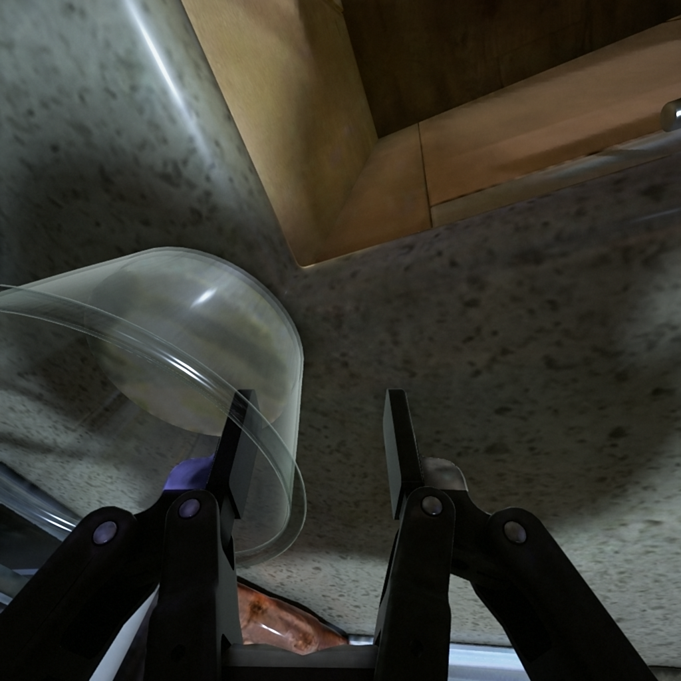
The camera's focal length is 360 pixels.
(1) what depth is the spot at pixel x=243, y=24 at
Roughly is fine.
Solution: I'd estimate 23 centimetres.
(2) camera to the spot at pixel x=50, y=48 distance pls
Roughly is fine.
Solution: 11 centimetres.
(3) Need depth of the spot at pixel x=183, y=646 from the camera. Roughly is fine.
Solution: Its depth is about 6 centimetres.
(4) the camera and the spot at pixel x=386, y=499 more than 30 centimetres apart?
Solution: No.
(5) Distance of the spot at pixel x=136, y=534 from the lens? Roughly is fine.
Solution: Maybe 9 centimetres.
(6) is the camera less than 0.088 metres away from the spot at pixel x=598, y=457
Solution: No.
